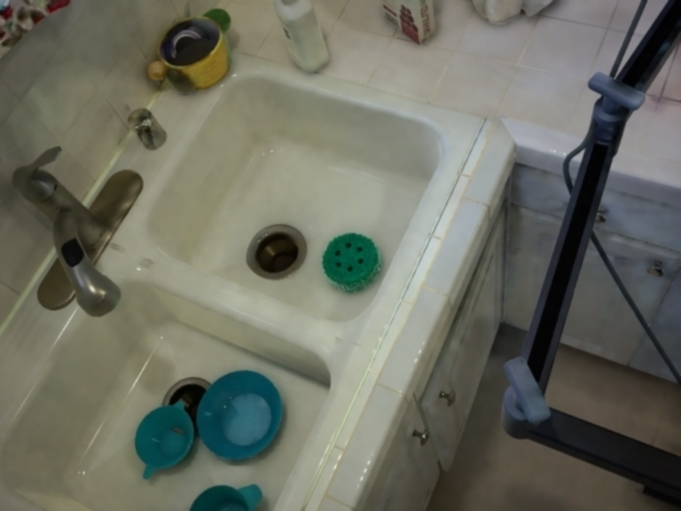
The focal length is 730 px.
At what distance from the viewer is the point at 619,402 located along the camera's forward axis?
71.30 inches

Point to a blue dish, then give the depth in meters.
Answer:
(243, 420), 1.216 meters

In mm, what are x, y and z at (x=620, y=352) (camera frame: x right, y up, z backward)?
(648, -225, -1691)

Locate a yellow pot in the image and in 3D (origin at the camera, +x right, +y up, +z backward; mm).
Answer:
(178, 77), at (-274, 301, -1234)

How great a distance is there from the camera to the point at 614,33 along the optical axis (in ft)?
3.882

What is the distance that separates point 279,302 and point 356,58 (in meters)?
0.454

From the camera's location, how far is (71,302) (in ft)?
3.737

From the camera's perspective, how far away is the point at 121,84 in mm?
1217

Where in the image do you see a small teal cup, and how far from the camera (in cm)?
(159, 423), 122.4 cm

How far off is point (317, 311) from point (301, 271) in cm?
8.9

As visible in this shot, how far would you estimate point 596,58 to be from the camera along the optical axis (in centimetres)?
116.9

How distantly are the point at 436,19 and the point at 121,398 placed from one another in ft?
2.803

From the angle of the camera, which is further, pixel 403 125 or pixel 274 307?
pixel 403 125

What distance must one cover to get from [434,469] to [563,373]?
48.6 cm

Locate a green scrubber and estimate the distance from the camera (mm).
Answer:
[363,264], 1258 mm

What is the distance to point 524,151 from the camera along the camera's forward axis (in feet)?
3.714

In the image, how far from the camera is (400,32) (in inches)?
49.86

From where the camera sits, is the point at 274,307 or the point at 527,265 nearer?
the point at 274,307

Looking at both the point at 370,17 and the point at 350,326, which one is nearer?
the point at 350,326

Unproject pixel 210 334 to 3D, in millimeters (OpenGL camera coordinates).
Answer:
(-228, -139, -1278)

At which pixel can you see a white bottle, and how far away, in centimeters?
(301,41), 118.9 centimeters

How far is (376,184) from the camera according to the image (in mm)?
1367
